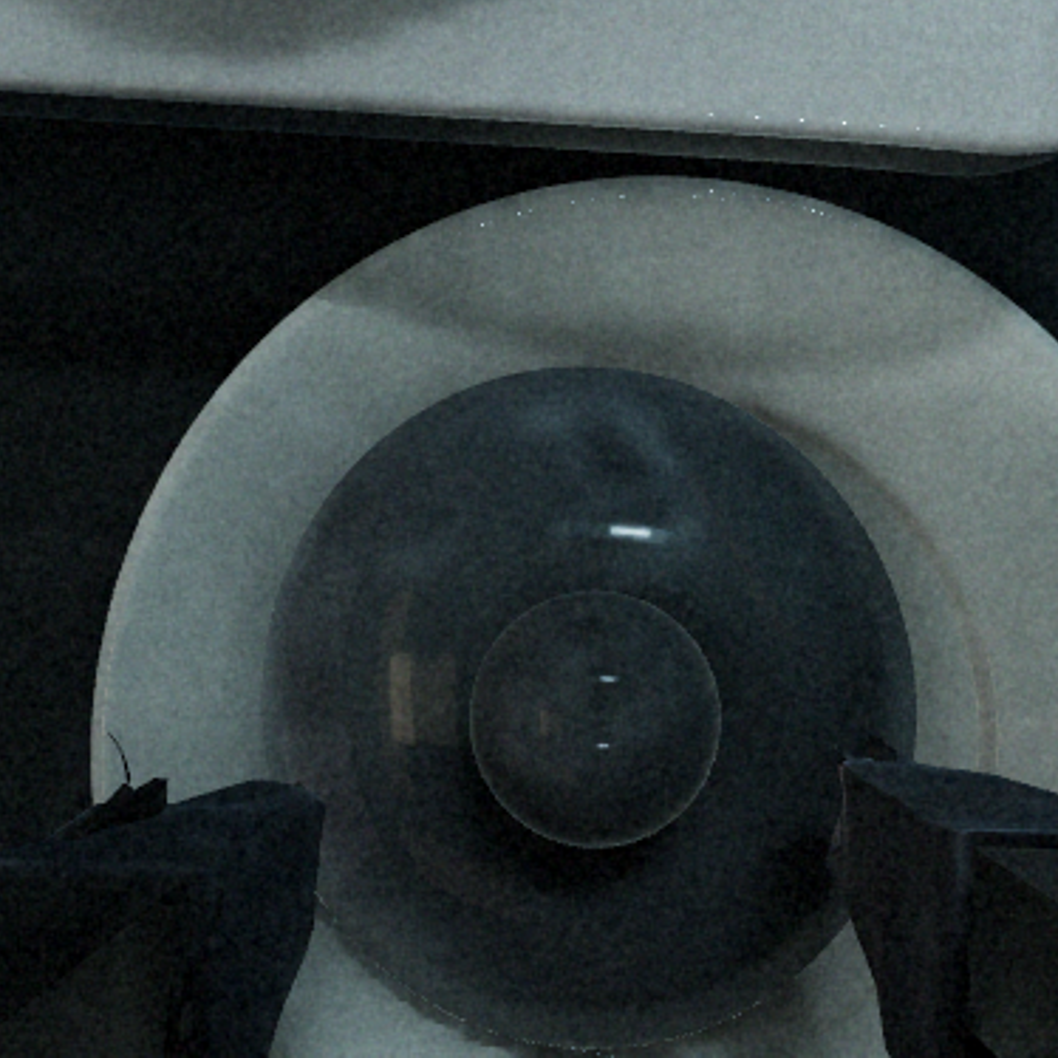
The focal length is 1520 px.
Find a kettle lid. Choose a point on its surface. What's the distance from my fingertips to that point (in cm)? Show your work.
Where the fingertips would meet: pixel (578, 766), depth ≈ 11.6 cm
Kettle lid: pixel (490, 722), depth ≈ 11.5 cm
Forward = object depth − fingertip depth = 11.5 − 11.6 = -0.1 cm
Right of the fingertips ≈ -0.7 cm
Down from the fingertips ≈ -0.4 cm
Total distance = √(forward² + right² + down²) = √((-0.1)² + (-0.7)² + (-0.4)²) = 0.8 cm
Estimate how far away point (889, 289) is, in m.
0.140
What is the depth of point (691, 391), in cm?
13.8
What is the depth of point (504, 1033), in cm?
13.2
